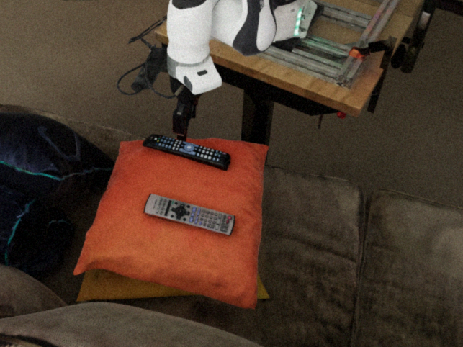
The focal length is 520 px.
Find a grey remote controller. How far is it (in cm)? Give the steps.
Location: (221, 222)
Edges: (145, 203), (233, 226)
Size in the image = √((233 − 145)² + (226 − 203)²) = 91 px
Actual size ≈ 19.6 cm
Distance = focal length × actual size / size in the image = 520 × 19.6 / 91 = 112.0 cm
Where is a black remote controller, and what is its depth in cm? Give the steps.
Location: (225, 161)
Edges: (146, 137), (230, 163)
Size in the image = √((230 − 146)² + (163 − 137)²) = 88 px
Actual size ≈ 21.3 cm
Distance = focal length × actual size / size in the image = 520 × 21.3 / 88 = 125.9 cm
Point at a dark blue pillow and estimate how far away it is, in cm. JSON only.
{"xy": [45, 142], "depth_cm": 116.8}
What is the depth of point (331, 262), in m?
1.284
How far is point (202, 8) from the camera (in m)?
0.964
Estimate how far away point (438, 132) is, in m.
2.195
